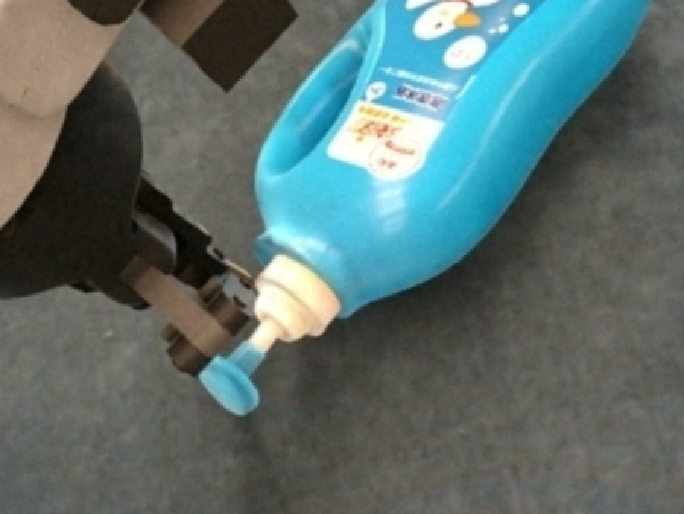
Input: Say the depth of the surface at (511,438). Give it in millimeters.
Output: 432 mm
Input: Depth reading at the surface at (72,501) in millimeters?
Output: 449 mm
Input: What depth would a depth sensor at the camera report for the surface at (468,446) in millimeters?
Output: 433 mm
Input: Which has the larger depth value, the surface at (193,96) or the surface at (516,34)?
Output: the surface at (193,96)
